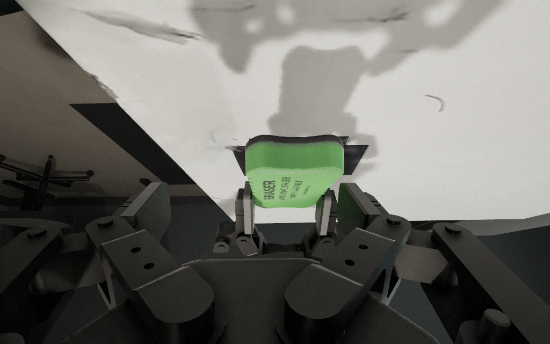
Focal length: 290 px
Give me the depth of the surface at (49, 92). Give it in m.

1.479 m

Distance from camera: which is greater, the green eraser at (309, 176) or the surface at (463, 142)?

the surface at (463, 142)

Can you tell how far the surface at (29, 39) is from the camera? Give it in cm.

114.9 cm

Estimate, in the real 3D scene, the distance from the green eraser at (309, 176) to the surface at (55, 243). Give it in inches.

4.6 in

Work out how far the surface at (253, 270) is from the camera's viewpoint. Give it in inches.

3.2 in

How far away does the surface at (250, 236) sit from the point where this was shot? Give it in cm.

23.4 cm

